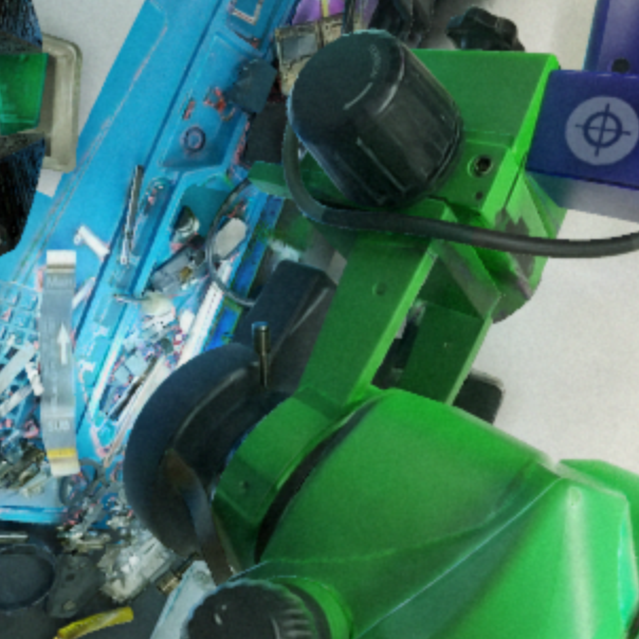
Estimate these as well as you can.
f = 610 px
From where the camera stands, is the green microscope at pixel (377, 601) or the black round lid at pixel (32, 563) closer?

The green microscope, I think.

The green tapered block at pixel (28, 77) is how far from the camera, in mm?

Somewhere near 170 millimeters.

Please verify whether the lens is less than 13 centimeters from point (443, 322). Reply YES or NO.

NO

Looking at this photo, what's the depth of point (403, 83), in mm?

168 millimeters.

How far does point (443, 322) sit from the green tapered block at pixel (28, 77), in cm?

~18.1 centimeters

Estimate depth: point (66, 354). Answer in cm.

Roughly 26.7 centimeters from the viewpoint.

